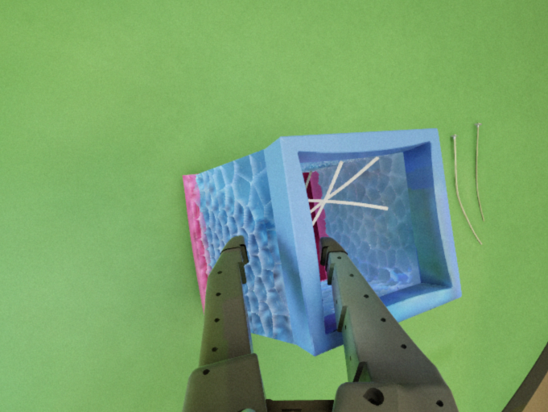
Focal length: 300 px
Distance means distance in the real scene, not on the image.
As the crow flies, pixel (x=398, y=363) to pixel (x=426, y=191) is 4.0 inches.
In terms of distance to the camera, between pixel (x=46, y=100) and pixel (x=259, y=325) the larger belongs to pixel (x=46, y=100).
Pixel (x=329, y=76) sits 12.7 inches from the camera.
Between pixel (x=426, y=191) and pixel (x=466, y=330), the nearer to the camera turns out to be pixel (x=426, y=191).
